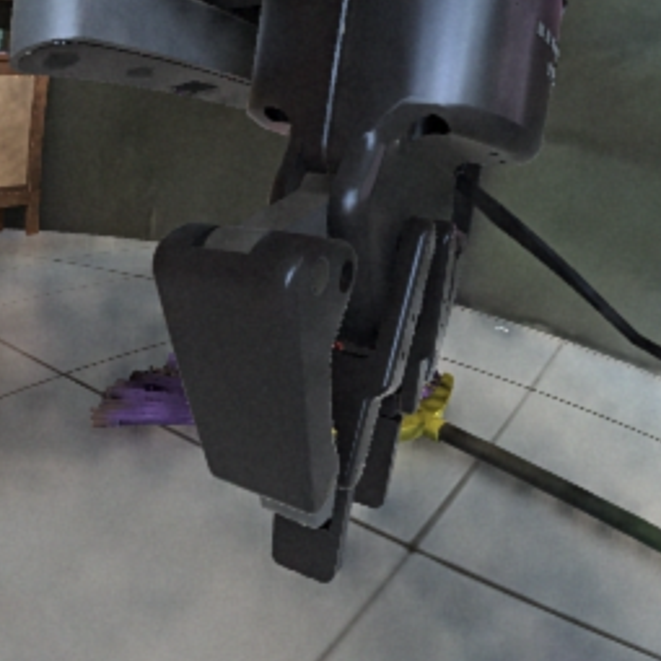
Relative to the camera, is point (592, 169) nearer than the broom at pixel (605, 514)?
no
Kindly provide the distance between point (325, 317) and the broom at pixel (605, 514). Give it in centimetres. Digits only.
34.4
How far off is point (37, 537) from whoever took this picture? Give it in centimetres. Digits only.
23.9
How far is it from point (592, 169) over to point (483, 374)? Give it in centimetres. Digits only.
58.1
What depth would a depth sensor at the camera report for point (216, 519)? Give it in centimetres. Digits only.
28.2
